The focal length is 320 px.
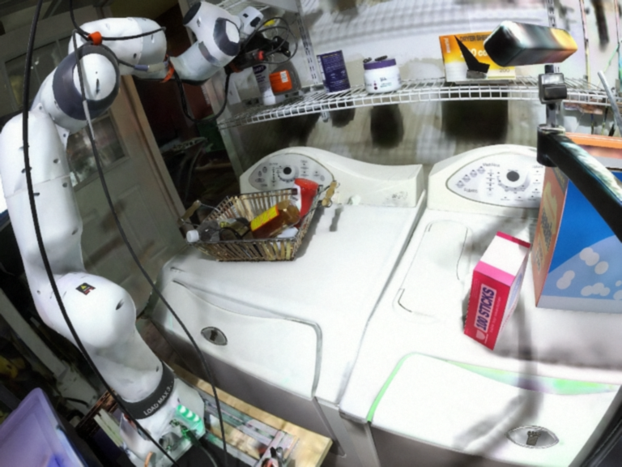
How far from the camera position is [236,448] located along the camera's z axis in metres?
0.49

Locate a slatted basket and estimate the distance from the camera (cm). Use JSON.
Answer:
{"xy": [284, 255], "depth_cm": 79.3}

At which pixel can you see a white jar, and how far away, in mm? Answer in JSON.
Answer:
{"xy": [389, 80], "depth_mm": 735}

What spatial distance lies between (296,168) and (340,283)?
0.49 m

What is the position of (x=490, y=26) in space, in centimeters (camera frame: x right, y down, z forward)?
(56.2, -64.9, 73.3)

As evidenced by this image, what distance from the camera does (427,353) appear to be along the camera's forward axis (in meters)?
0.48

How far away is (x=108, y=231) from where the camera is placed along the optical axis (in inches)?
69.04

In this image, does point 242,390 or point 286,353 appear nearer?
point 286,353

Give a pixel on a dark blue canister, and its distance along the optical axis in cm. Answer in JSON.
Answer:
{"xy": [334, 83], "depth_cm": 90.6}

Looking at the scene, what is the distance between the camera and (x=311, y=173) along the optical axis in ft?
3.29

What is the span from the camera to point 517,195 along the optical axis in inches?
26.52

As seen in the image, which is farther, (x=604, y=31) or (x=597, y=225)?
(x=604, y=31)

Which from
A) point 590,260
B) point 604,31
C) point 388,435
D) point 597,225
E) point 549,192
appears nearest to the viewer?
point 597,225

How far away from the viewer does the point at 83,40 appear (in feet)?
1.09

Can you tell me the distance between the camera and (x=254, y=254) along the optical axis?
0.82 meters

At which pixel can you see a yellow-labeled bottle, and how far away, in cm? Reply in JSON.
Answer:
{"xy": [281, 216], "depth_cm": 77.8}

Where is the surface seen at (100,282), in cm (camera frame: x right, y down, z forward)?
(-27.8, 6.5, 35.2)

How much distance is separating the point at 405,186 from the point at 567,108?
0.63 metres

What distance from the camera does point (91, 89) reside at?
30.8cm

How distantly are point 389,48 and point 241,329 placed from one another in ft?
3.21

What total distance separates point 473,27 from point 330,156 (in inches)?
25.60
